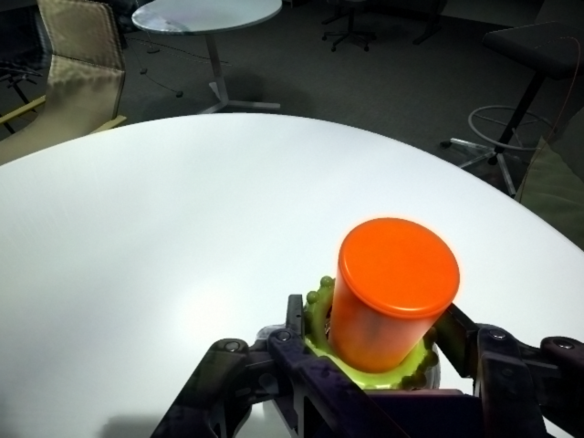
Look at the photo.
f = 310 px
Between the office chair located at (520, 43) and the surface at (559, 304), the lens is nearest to the surface at (559, 304).
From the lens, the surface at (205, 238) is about 35.7cm away.
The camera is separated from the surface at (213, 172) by 43.4cm.
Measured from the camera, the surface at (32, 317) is 30.0cm away.
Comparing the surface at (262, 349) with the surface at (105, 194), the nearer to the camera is the surface at (262, 349).
